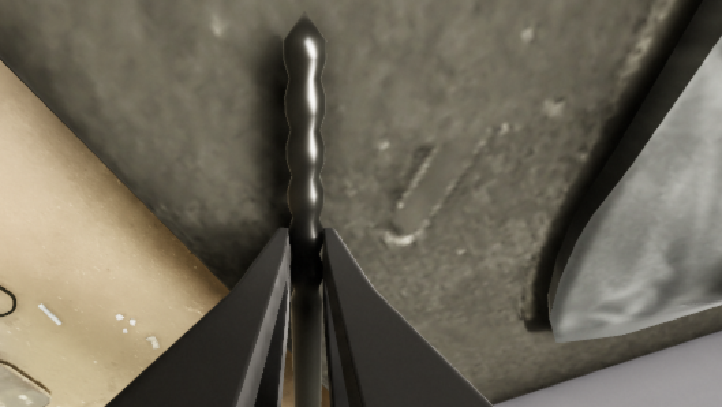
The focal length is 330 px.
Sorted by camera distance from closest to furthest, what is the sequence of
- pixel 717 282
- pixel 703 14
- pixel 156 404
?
pixel 156 404 < pixel 703 14 < pixel 717 282

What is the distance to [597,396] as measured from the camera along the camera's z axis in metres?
0.14

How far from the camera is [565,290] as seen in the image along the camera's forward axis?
0.396 ft

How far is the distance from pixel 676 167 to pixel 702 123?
11 millimetres

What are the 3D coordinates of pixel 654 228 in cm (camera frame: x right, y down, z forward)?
(7.9, 0.7, 10.9)

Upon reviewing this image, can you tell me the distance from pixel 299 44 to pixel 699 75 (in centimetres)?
9.5

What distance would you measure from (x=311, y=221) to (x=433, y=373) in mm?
51

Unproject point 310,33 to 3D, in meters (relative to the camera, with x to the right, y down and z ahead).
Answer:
(-0.013, -0.037, 0.069)

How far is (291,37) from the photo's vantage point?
0.07 metres

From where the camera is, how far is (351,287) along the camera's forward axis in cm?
6.2

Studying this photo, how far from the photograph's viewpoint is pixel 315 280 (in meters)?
0.09

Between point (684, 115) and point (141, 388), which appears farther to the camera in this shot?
point (684, 115)

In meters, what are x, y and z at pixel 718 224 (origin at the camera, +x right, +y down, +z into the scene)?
(0.091, 0.005, 0.105)

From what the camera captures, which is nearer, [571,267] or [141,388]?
[141,388]

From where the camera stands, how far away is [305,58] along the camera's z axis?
69 mm

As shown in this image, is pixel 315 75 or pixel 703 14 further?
pixel 703 14

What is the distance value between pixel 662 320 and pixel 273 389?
135mm

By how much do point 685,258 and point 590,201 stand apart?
29 mm

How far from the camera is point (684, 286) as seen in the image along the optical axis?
117 mm

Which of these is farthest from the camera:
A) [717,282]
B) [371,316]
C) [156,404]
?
[717,282]

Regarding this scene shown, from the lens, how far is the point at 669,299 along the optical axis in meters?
0.12

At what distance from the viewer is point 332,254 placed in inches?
2.94
